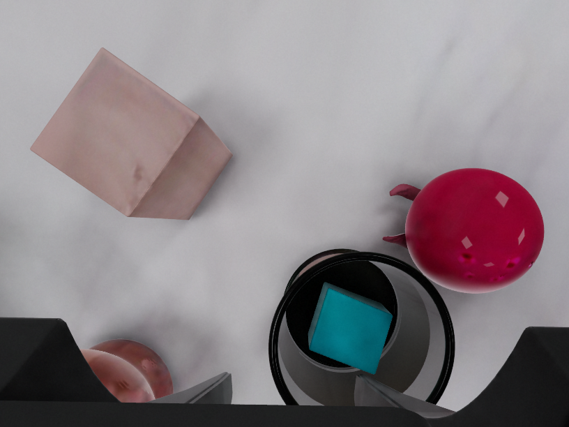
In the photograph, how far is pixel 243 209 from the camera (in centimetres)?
30.3

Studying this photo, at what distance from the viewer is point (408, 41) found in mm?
304

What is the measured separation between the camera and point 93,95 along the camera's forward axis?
204 millimetres

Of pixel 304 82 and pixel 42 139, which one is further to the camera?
pixel 304 82

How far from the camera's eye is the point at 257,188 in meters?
0.30

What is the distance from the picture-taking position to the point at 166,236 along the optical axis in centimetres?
30.4

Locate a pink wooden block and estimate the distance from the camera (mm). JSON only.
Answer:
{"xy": [150, 160], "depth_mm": 202}

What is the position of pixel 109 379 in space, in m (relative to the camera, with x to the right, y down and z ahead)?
(-0.089, 0.084, 0.219)

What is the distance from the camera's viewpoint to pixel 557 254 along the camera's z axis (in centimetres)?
29.5

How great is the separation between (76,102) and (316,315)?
18.6cm

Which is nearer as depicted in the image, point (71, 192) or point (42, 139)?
point (42, 139)

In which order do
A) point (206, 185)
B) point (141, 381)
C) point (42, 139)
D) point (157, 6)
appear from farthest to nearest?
1. point (157, 6)
2. point (206, 185)
3. point (141, 381)
4. point (42, 139)

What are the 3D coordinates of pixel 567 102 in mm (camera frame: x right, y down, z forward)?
(213, -83, 299)

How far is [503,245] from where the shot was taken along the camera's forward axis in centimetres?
22.1

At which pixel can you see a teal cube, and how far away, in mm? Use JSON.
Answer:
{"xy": [352, 336], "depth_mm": 255}

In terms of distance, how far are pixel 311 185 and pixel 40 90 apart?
0.689 feet

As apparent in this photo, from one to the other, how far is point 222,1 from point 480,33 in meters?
0.20

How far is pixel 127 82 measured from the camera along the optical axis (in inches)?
8.03

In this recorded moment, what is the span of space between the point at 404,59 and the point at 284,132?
0.10 metres
